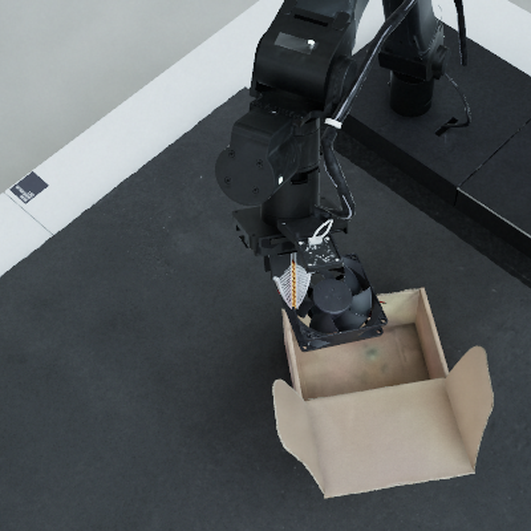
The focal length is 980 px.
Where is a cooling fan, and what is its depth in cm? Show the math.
Position in the image: (323, 307)
Edges: (290, 323), (374, 290)
Size in the image = √((374 − 290)² + (323 − 290)²) = 90 px
Real size ≈ 9.6 cm
Distance from the camera = focal length × real size ÷ size in the image = 980 × 9.6 ÷ 90 = 104.5 cm
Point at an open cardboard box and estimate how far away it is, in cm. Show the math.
Position in the image: (398, 433)
Edges: (275, 408), (488, 374)
Size in the image = √((488 − 275)² + (408 − 374)²) = 216 px
Real size ≈ 22.7 cm
Distance from the camera = focal length × real size ÷ size in the image = 980 × 22.7 ÷ 216 = 103.0 cm
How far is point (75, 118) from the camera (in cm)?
243.8
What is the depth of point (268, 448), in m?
1.170
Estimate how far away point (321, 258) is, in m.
0.888
